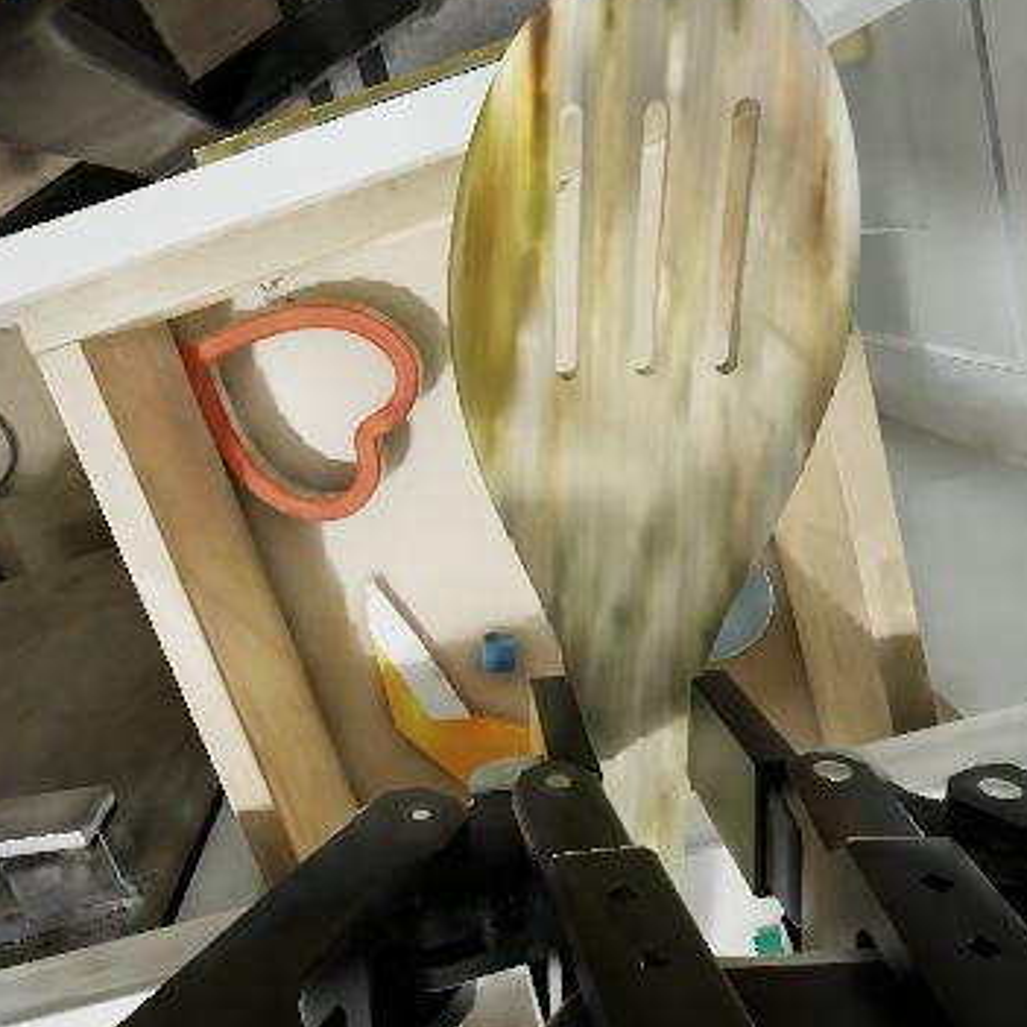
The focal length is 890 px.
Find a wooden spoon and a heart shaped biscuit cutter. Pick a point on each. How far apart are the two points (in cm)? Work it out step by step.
Wooden spoon: pixel (636, 475), depth: about 14.4 cm
Heart shaped biscuit cutter: pixel (267, 490), depth: about 40.4 cm
Offset across the image: about 11.0 cm
Depth offset = 40.4 - 14.4 = 26.0 cm
Straight-line distance = sqrt(offset across the image^2 + depth offset^2) = sqrt(11.0^2 + 26.0^2) = 28.2 cm
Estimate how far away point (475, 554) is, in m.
0.454
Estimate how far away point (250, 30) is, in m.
1.044
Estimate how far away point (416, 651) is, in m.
0.458
